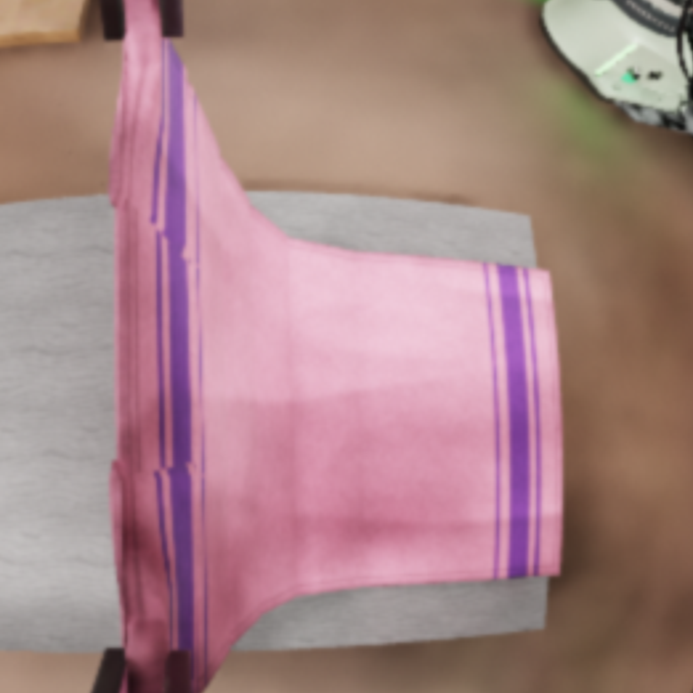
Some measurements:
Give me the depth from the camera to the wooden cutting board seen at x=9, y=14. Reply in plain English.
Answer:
Somewhere near 53.5 cm.
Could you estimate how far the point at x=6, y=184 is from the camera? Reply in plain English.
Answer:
52.0 cm, roughly.
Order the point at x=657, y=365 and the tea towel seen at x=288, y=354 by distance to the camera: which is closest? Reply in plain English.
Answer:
That's the tea towel seen at x=288, y=354.
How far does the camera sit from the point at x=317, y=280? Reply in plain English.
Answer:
Around 45.9 cm.
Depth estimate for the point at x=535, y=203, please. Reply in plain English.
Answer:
That's 65.7 cm.
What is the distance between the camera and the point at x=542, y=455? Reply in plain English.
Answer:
About 49.6 cm from the camera.
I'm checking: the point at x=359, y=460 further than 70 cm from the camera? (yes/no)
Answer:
No.
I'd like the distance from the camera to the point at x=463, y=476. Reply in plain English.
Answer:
47.3 cm, roughly.
